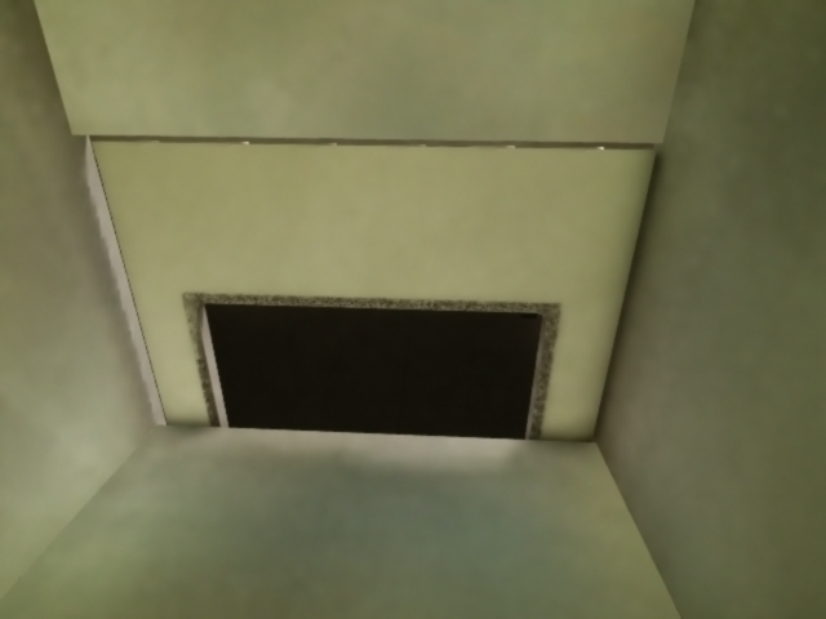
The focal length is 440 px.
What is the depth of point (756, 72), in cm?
15.8
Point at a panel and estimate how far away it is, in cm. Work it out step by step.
Position in the image: (305, 274)
Opposite edges: (130, 288), (624, 295)
Span in the image = √((624 − 130)² + (295 − 288)²) = 494 px
Physical span ≈ 29.7 cm
Distance = focal length × physical span / span in the image = 440 × 29.7 / 494 = 26.5 cm
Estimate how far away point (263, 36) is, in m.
0.212
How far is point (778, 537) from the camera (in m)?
0.142
